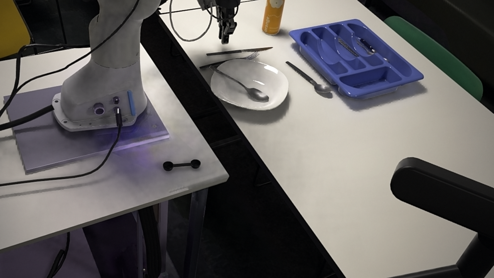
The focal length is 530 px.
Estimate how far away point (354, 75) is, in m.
1.56
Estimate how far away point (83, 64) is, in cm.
146.1
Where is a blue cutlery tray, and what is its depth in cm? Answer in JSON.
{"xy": [329, 54], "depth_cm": 168.9}
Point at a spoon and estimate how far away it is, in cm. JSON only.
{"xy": [321, 89], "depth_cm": 154.8}
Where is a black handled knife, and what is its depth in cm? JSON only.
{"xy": [242, 50], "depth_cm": 163.8}
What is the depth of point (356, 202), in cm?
124.5
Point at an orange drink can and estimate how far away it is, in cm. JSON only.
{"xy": [268, 27], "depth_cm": 171.1}
